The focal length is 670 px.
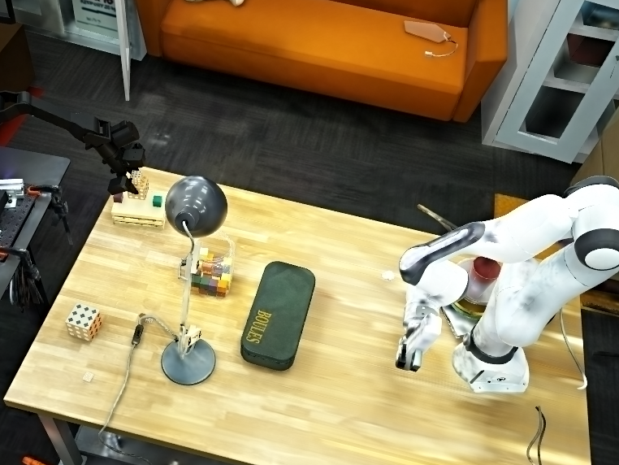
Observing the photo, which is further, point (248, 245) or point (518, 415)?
point (248, 245)

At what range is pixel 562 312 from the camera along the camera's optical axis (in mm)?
2112

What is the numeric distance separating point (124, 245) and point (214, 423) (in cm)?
65.2

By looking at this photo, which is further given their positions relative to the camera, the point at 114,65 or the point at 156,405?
the point at 114,65

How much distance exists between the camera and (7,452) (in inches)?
90.34

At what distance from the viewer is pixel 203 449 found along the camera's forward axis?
1.68 meters

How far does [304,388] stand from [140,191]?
0.77m

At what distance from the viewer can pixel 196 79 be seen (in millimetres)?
3715

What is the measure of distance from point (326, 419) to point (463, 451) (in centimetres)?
37.1

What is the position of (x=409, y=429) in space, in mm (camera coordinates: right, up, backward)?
(268, -531, -1791)

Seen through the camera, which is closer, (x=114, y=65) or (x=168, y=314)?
(x=168, y=314)

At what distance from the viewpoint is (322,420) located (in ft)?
5.82

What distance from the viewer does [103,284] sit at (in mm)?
1949

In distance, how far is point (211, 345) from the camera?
1.87m

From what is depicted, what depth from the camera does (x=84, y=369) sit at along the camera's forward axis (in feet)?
5.81

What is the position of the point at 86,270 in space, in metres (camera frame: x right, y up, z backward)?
(-0.671, -0.113, -1.973)

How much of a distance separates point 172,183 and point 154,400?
790 mm
